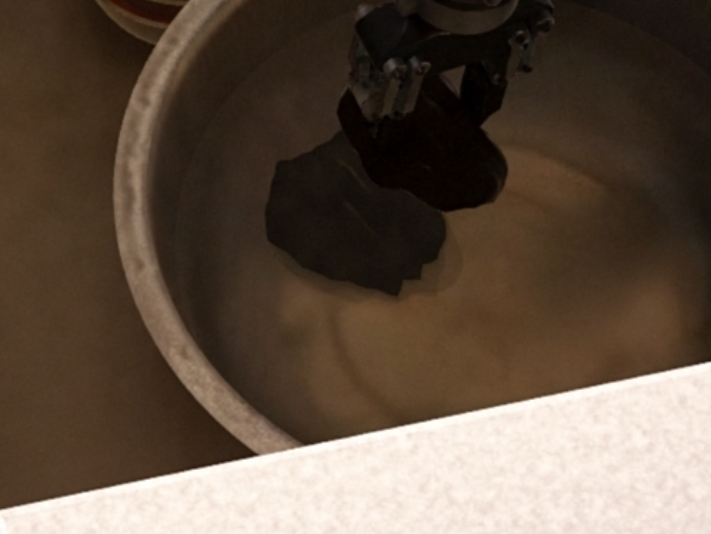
Question: depth from camera for the spot at pixel <137, 489>
Answer: ~1.18 m

Question: Under 1 m from the camera, the spot at pixel <123, 197>?
Answer: no

Question: The spot at pixel <371, 26> is how far from the camera?
Answer: ~2.06 m

Question: The spot at pixel <377, 116> and the spot at pixel <371, 26>: distance?
Answer: ~0.05 m

Question: What depth would a depth sensor at the camera report for the spot at pixel <377, 116>?
Answer: ~2.09 m

Question: Estimate the camera's range to the spot at pixel <487, 190>.
Answer: ~2.13 m

Question: What depth would a depth sensor at the camera report for the spot at pixel <663, 37>?
Answer: ~2.25 m

Question: Work out how far the spot at pixel <523, 0> is from the camera's viewpoint.
Answer: ~2.07 m

